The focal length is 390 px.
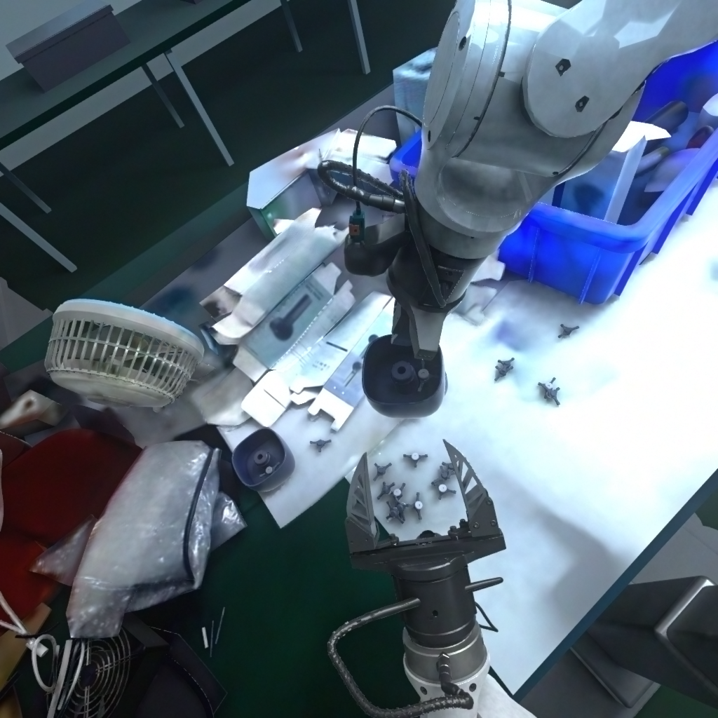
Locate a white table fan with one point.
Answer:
(111, 350)

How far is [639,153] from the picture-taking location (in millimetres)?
551

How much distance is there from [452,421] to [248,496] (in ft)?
1.179

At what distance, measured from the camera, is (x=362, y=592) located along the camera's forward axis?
1.785 feet

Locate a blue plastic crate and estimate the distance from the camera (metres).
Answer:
(561, 261), 0.650 metres

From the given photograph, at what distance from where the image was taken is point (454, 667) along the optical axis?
34.4 cm

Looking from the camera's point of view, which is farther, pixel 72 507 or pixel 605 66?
pixel 72 507

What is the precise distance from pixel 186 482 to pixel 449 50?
1.961 ft

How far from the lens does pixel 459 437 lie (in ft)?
2.031

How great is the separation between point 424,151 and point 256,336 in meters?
0.524

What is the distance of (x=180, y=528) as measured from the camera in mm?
545

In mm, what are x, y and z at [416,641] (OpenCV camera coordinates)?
(54, 263, 367)

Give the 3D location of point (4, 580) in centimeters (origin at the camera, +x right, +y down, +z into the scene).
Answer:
(-55.6, 34.8, 61.9)

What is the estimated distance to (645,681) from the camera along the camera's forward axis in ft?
2.830

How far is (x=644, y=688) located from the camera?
858mm

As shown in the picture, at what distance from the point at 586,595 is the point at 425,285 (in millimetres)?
445

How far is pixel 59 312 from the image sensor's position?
63.3 cm

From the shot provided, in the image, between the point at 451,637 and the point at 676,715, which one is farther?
the point at 676,715

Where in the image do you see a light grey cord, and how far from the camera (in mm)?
(73, 683), 505 mm

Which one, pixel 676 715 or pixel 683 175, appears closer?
pixel 683 175
